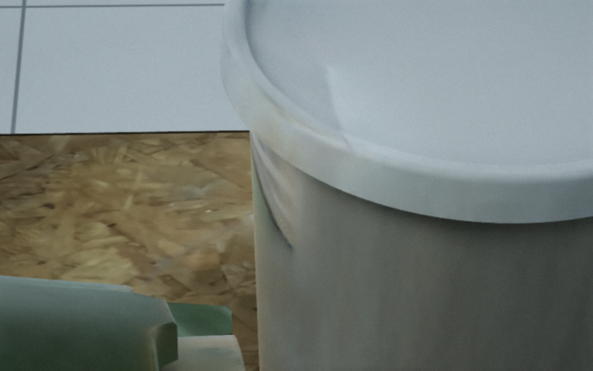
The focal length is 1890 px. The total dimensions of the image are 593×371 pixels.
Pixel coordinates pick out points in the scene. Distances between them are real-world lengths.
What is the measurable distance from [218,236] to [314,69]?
0.484 feet

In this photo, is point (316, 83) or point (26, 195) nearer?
point (316, 83)

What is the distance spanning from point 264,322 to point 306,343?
0.026m

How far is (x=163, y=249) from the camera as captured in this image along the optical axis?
1.890ft

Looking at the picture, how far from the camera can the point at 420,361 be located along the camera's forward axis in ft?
1.491

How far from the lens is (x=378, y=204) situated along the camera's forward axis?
1.407 feet

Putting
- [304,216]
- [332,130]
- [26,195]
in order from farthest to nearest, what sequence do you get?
[26,195]
[304,216]
[332,130]

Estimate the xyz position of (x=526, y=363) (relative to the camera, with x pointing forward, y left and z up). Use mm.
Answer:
(454, -55, -43)

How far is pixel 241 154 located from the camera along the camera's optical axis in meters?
0.616

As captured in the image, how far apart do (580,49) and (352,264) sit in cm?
7.6

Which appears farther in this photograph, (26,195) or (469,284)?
(26,195)

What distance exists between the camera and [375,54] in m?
0.449

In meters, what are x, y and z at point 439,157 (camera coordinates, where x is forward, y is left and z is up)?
(0.418, -0.032, 0.006)

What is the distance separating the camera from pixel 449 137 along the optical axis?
1.389ft

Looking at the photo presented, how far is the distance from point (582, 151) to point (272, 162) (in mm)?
77

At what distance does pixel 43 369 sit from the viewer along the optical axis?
11.15 inches

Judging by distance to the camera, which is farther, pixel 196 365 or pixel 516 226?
pixel 516 226

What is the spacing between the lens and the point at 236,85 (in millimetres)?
442

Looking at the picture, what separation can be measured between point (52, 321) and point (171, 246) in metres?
0.280

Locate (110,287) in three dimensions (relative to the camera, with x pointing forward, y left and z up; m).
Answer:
(0.320, 0.032, -0.017)

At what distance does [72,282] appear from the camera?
32.3cm

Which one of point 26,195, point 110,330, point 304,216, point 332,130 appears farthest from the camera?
point 26,195

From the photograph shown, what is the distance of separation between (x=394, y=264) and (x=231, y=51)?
2.49 inches
